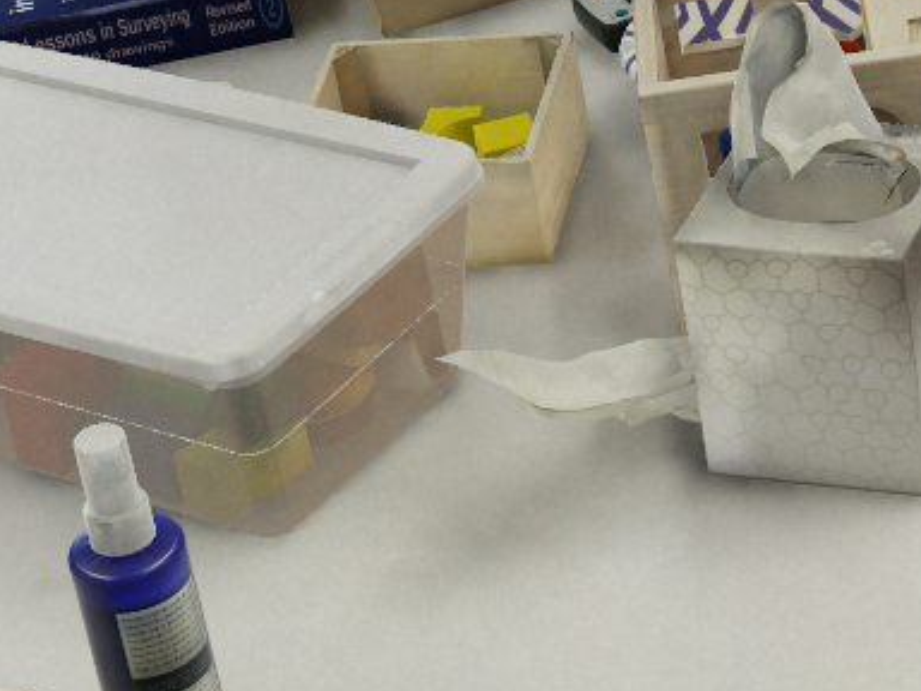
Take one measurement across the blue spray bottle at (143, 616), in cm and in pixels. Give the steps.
Actual size ~ 4.9 cm
Edge pixels: (86, 631), (201, 602)
Size in pixels = sqrt((201 - 86)**2 + (631 - 602)**2) = 119 px
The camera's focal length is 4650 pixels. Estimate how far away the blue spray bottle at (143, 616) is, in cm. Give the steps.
Depth = focal length * actual size / size in pixels = 4650 * 4.9 / 119 = 191.5 cm
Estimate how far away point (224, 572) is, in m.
2.16
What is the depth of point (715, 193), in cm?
213.3
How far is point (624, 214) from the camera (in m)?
2.38
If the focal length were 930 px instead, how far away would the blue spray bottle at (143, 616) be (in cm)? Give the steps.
Depth = focal length * actual size / size in pixels = 930 * 4.9 / 119 = 38.3 cm
